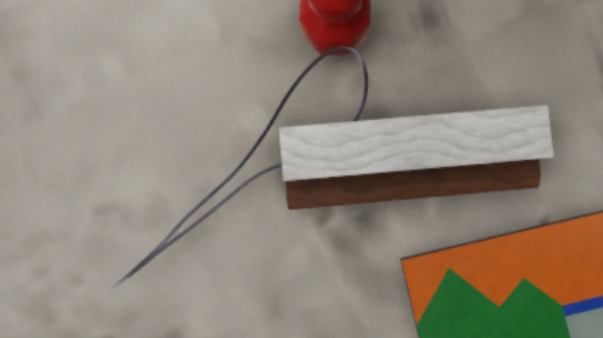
Q: So how long's the bar? Reply in plain English.
A: 107 millimeters or so.
Q: Report the depth value at the red two-lobed ornament. Reply in plain English.
A: 115 millimeters from the camera.
Q: open gripper how much for the bar? Reply in plain English.
A: Maybe 35 millimeters.
Q: From where this photo was taken, how far away is the bar? Reply in plain English.
A: 130 millimeters from the camera.
